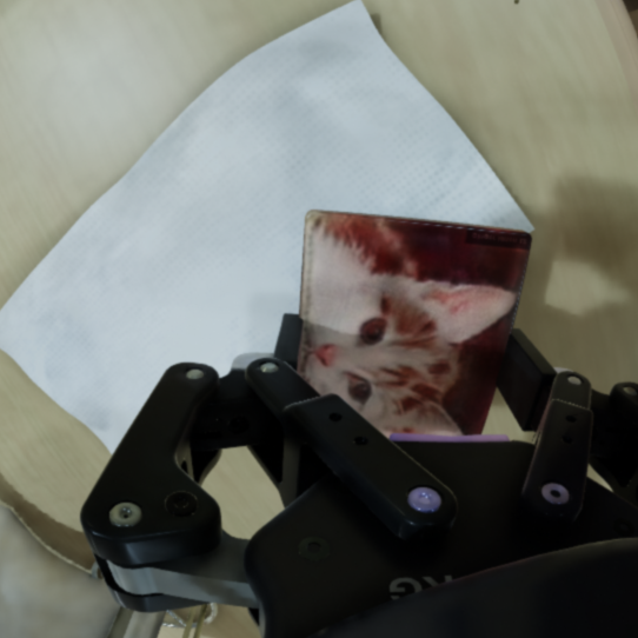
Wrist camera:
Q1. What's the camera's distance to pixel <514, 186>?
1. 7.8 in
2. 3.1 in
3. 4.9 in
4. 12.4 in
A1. 1. 7.8 in

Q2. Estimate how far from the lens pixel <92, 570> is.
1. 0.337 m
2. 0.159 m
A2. 1. 0.337 m

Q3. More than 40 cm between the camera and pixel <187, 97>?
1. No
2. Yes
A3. 1. No

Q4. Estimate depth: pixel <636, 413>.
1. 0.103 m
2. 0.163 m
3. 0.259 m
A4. 1. 0.103 m

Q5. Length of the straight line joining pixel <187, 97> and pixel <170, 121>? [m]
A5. 0.015 m

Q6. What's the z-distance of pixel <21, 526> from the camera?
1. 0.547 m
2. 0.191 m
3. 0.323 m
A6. 3. 0.323 m

